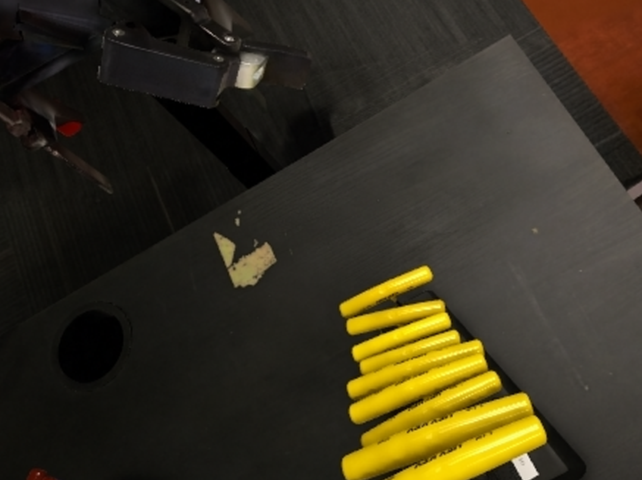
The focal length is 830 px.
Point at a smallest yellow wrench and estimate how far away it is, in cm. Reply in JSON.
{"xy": [410, 278], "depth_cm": 66.3}
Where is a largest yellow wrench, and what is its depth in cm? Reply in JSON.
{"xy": [467, 454], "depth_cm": 49.9}
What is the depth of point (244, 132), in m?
1.150
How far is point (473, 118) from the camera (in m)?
0.826
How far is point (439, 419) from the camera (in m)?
0.535
